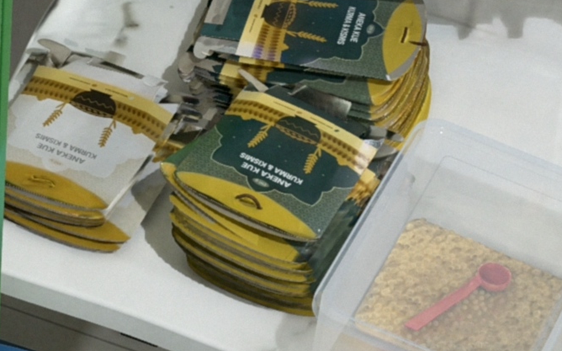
Input: camera to the clear plastic container at (x=463, y=231) distance pls
Output: Roughly 2.81m from the viewpoint.
Input: What's the camera's distance to the spot at pixel (x=247, y=98)?
Output: The depth is 2.96m.
Input: does the green yellow packaging box at (x=286, y=181) sit further than 5m away from the lens
Output: nope
Input: Let me know the depth of the spot at pixel (x=324, y=157).
Output: The depth is 2.91m.
